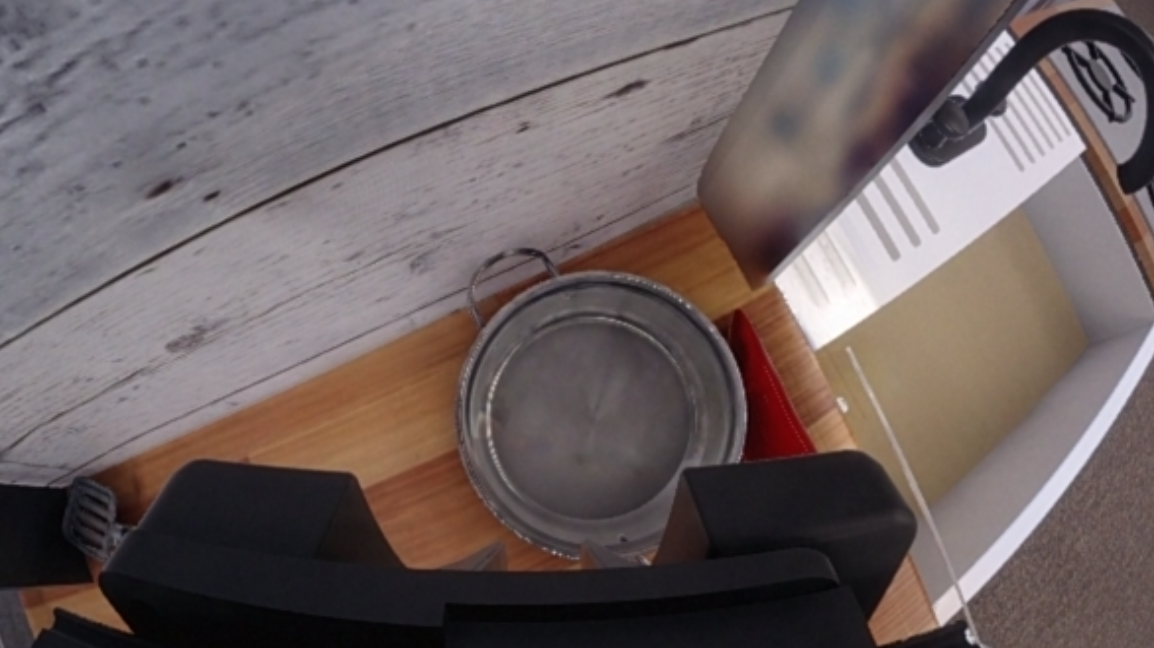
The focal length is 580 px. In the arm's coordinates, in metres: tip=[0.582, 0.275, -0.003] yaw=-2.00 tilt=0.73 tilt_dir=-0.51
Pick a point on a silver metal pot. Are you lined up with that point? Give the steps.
Silver metal pot: pixel (544, 375)
Spot straight below the gripper: (539, 539)
Gap right in the picture ≈ 0.005 m
Gap up in the picture ≈ 0.059 m
Picture right, in the arm's axes = (cos(yaw), sin(yaw)) = (cos(-2.00), sin(-2.00)) = (-0.416, -0.909)
Picture up, in the arm's axes = (-sin(yaw), cos(yaw)) = (0.909, -0.416)
Move = gap right * picture right + gap up * picture up = 0.005 * (-0.416, -0.909) + 0.059 * (0.909, -0.416) = (0.052, -0.029) m
Goal = tip + move = (0.582, 0.275) + (0.052, -0.029) = (0.634, 0.246) m
Length of the move = sqrt(0.052^2 + (-0.029)^2) = 0.060 m
Lined up (within 0.02 m)? 0.060 >= 0.02, so no
